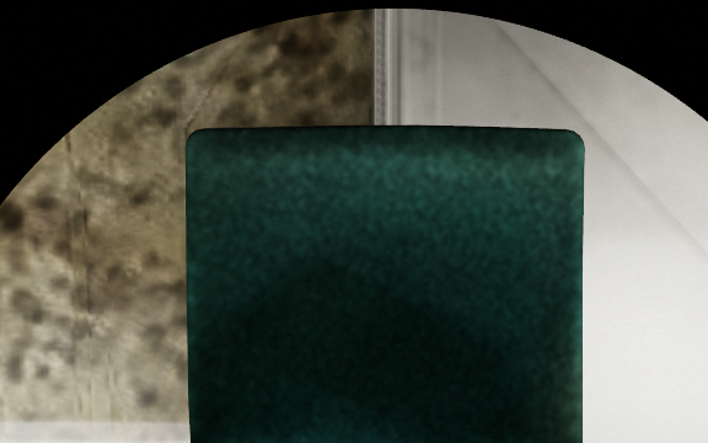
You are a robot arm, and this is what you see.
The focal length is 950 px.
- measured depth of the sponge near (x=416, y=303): 6.6 inches
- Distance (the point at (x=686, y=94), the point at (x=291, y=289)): 6.0 inches
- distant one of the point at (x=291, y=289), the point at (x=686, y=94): the point at (x=291, y=289)
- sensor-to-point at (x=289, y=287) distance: 6.6 inches
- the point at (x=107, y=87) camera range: 0.7 inches
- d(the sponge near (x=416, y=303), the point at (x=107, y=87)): 6.0 inches
